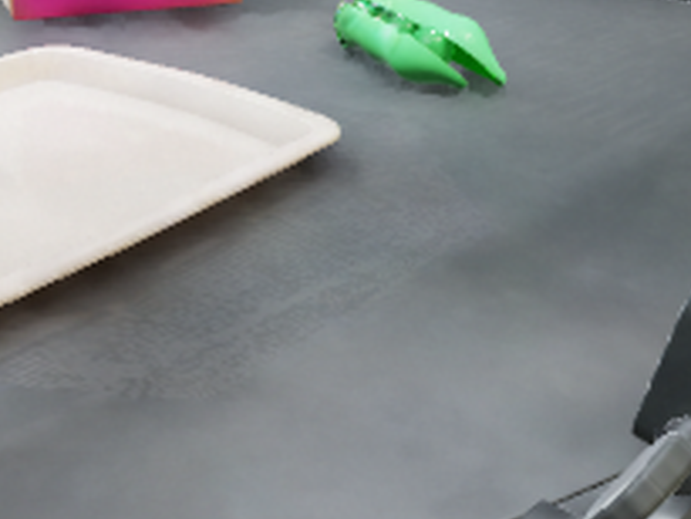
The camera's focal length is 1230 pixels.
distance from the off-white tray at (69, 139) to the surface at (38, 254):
90 millimetres
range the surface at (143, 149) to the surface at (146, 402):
157 millimetres
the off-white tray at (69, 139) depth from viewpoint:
435 millimetres
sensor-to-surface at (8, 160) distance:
415 millimetres
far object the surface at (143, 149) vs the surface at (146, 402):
the surface at (143, 149)
